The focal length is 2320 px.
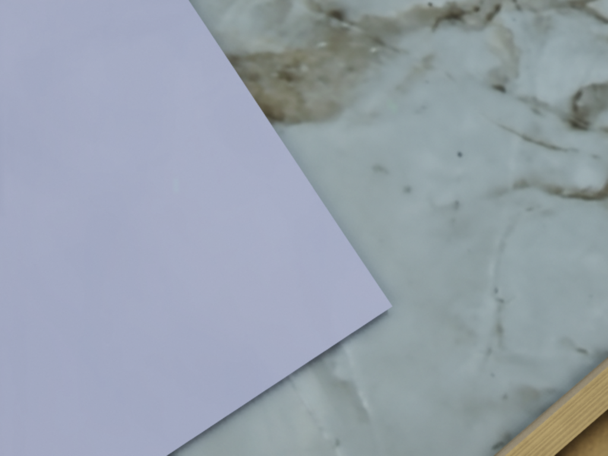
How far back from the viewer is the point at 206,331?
23.67 inches

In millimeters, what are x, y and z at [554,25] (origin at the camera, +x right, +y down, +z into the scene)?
(67, -54, 617)

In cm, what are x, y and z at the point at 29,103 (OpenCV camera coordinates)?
(-7.2, -3.2, 60.6)

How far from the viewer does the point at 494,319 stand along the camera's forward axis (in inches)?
23.92

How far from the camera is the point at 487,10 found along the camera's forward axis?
617mm

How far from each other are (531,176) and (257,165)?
7.2cm

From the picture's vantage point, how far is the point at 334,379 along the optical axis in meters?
0.60

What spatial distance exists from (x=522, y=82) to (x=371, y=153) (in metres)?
0.04

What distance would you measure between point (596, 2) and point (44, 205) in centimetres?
15.6

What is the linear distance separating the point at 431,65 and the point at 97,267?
4.07 inches

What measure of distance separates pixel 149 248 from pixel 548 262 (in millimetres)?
105

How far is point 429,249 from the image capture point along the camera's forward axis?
609mm

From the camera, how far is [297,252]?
0.60 meters

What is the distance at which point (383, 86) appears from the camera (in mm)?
613

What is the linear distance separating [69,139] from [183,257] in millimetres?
43

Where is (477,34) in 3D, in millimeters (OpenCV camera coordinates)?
(46, -51, 616)

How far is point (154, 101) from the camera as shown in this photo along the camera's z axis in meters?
0.61

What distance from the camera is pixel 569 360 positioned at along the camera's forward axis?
0.61 meters
